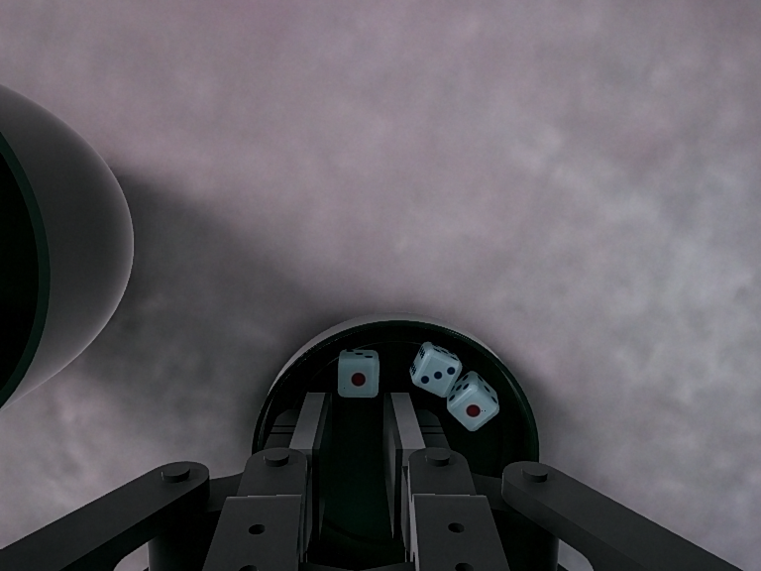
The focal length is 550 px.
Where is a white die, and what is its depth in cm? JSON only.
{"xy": [465, 400], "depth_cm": 15.3}
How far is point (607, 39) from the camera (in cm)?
15.4
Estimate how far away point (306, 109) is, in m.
0.15
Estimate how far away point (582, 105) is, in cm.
15.6
